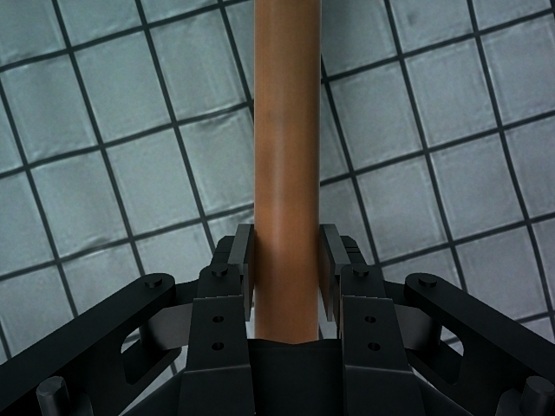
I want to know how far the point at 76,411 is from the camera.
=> 0.078 m.
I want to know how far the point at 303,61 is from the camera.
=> 0.139 m.
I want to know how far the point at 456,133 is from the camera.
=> 0.189 m.
